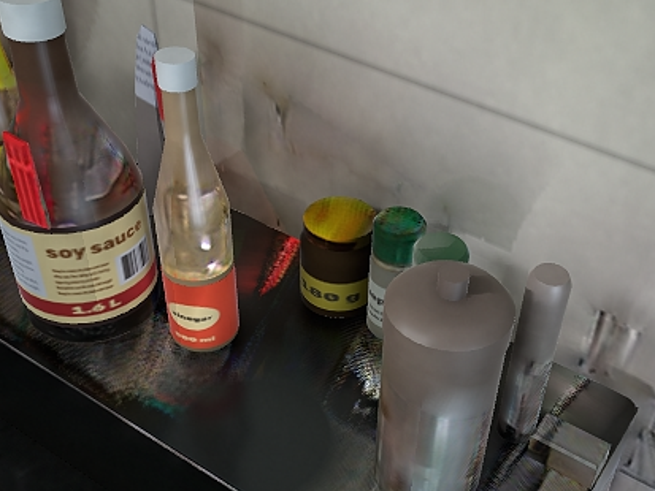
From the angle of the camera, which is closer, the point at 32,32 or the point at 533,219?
the point at 32,32

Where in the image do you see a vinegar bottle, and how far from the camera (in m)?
(191, 175), 0.610 m

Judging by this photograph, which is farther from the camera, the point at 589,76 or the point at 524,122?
the point at 524,122

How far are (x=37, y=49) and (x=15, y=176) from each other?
0.09 metres

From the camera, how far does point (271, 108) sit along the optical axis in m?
0.76

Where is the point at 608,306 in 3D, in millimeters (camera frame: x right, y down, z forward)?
(219, 47, 640)

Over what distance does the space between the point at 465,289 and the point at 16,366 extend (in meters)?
0.82

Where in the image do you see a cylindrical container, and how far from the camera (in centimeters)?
(441, 453), 54.1 centimeters

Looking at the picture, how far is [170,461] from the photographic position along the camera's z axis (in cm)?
101.3

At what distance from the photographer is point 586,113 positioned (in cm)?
57.0

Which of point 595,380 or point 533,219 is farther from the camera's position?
point 595,380

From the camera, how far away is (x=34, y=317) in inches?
27.89

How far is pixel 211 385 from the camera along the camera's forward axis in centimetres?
68.1

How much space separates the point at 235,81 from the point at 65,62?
0.19 meters

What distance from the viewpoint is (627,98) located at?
1.792 feet

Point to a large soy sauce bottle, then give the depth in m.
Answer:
(86,190), 0.631 m

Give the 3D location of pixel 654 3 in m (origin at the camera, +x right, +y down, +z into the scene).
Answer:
(0.200, -0.149, 0.505)

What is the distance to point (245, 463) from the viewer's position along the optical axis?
2.039ft

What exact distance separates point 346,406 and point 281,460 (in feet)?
0.23

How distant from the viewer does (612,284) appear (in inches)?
24.68
